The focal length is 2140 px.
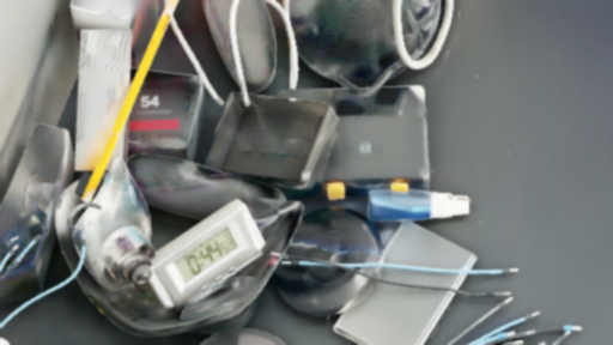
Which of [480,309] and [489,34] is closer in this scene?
[480,309]

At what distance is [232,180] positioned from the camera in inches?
76.44

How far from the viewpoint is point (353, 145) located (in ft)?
6.457

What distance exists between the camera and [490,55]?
2054 mm

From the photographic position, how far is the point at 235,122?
200.3 centimetres

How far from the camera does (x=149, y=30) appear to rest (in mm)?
2039

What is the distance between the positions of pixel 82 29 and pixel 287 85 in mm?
205

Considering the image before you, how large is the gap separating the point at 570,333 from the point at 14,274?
0.496m

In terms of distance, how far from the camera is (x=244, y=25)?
2020 millimetres

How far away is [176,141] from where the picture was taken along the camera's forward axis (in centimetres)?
194.8

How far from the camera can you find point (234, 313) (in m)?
1.882

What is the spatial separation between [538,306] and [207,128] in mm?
358

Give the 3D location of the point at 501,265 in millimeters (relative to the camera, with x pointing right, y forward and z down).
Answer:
(176, 1936, 84)

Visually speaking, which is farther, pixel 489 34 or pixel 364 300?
pixel 489 34

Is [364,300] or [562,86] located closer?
[364,300]

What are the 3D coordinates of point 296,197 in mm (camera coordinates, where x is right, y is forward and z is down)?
(-9, 1973, 23)

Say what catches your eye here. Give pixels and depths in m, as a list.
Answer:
- black open tray (281, 145): 1.966 m
- digital clock (198, 265): 1.887 m
- long thin yellow stick (107, 155): 1.918 m

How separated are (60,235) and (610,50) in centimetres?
56.0
